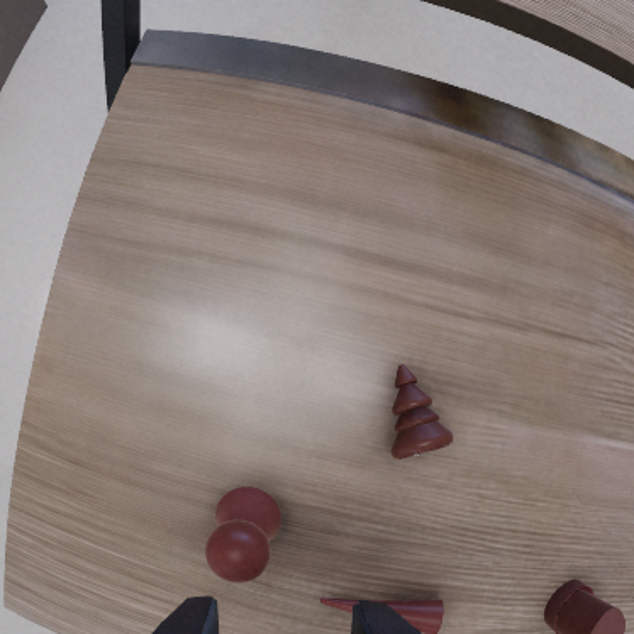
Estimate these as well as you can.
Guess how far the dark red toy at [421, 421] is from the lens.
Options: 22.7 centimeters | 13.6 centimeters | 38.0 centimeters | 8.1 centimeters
22.7 centimeters
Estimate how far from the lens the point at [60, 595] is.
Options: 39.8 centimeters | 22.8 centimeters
22.8 centimeters
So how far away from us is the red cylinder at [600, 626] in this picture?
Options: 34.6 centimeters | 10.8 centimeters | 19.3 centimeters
19.3 centimeters
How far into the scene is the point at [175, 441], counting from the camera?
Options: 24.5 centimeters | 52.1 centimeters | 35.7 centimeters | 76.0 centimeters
24.5 centimeters
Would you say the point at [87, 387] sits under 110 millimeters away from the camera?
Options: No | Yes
No
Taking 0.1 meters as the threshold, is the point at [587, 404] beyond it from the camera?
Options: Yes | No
Yes
